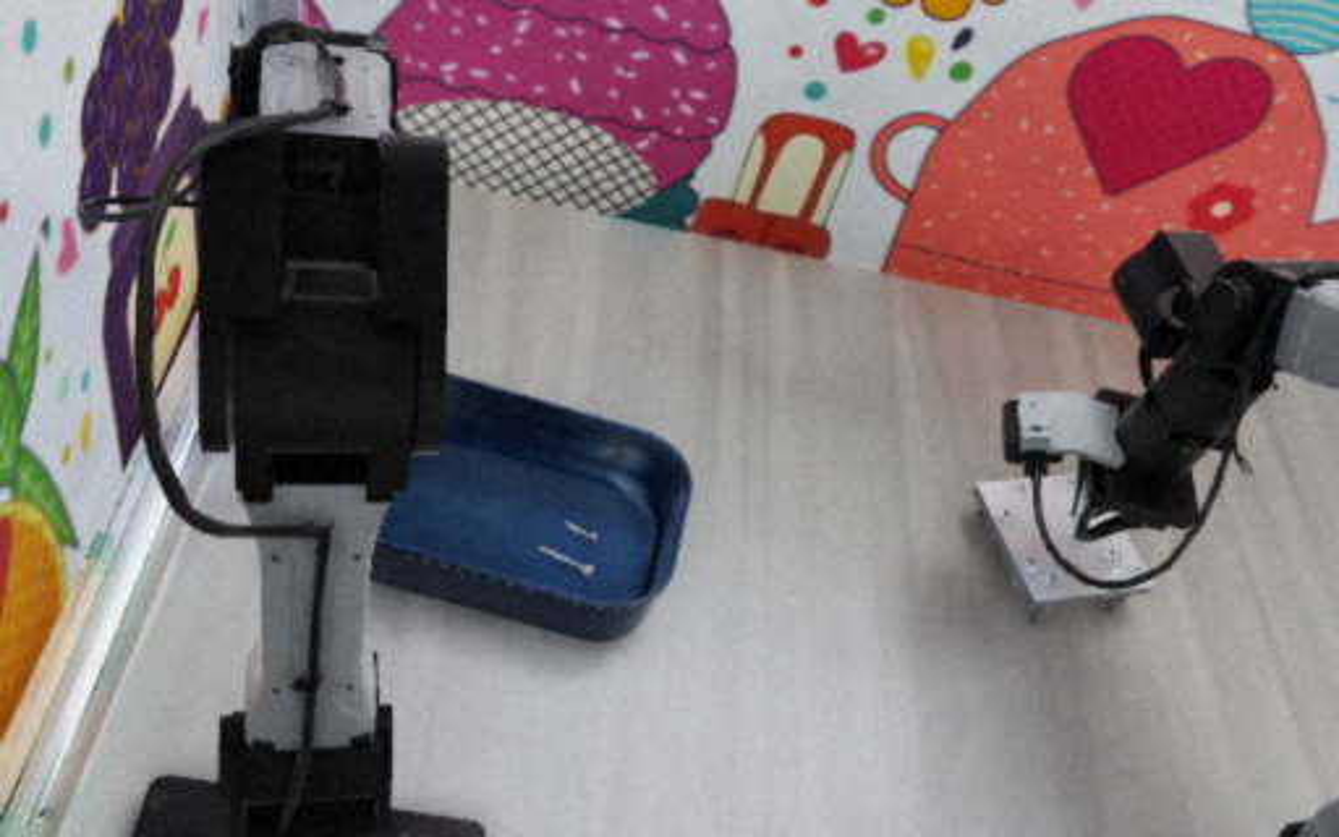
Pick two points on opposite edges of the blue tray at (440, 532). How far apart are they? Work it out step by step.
True span ≈ 16.9 cm
Edges: (506, 619), (567, 407)
Apparent span = √((567 - 506)² + (619 - 407)²) = 221 px
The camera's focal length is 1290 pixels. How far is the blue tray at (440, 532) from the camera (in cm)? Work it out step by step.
Distance = focal length · true span / apparent span = 1290 · 16.9 / 221 = 98.6 cm
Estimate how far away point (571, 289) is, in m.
1.143
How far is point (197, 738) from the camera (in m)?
0.806
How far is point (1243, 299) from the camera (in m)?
0.759
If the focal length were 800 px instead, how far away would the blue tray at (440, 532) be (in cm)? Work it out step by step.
Distance = focal length · true span / apparent span = 800 · 16.9 / 221 = 61.2 cm
